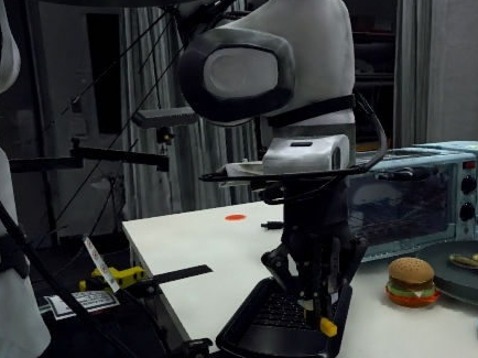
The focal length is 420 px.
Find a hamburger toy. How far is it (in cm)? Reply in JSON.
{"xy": [408, 289], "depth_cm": 63.8}
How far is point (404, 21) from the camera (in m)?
1.693
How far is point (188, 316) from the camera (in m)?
0.657
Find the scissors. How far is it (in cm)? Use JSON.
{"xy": [466, 264], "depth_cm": 75.0}
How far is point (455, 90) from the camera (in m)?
1.536
